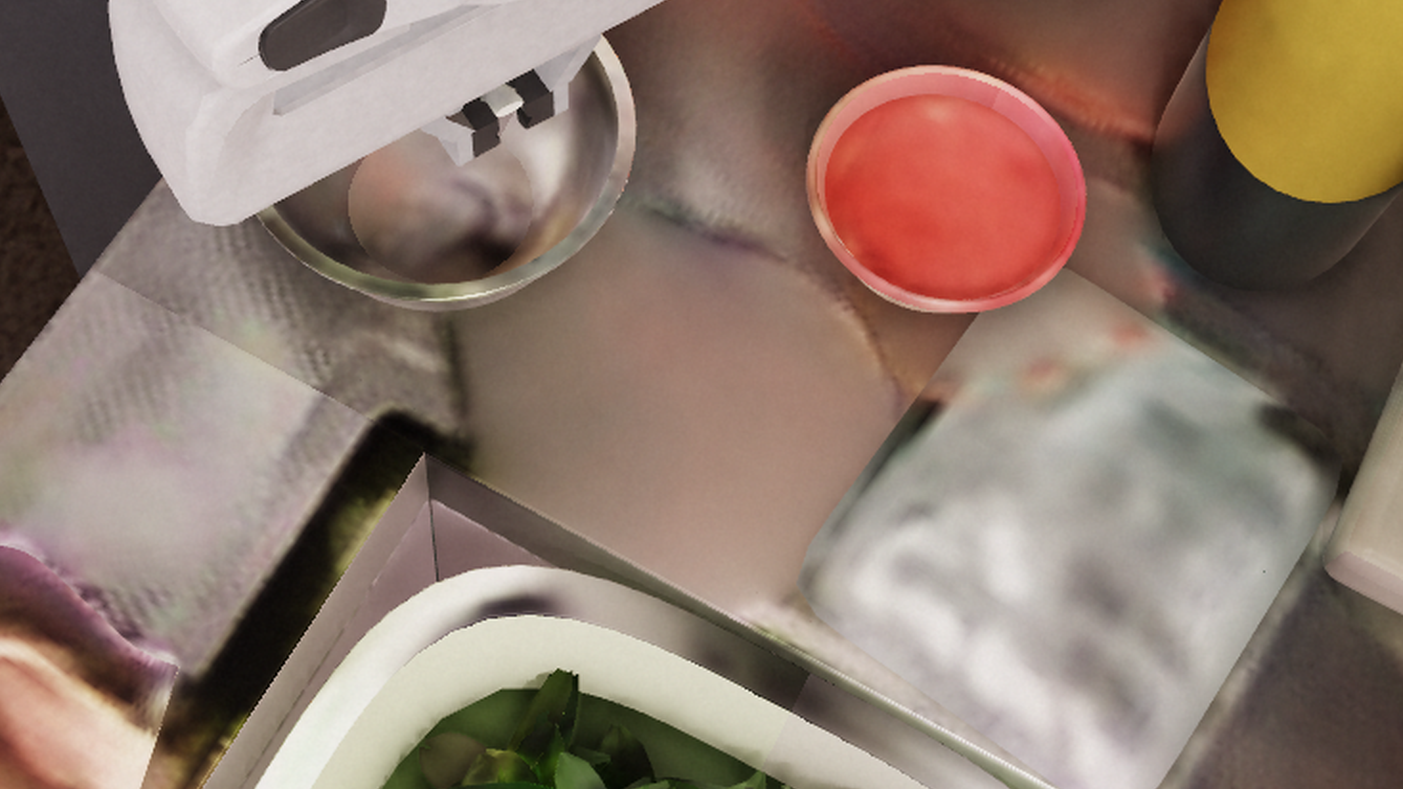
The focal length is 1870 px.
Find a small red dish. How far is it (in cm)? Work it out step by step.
Location: (931, 213)
Edge pixels: (805, 188), (1084, 188)
Size in the image = 1084 - 805 = 279 px
Actual size ≈ 9.7 cm
Distance from the camera = focal length × actual size / size in the image = 1870 × 9.7 / 279 = 65.0 cm
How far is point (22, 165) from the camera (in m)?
1.573
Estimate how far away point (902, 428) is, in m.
0.629
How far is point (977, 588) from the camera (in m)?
0.595
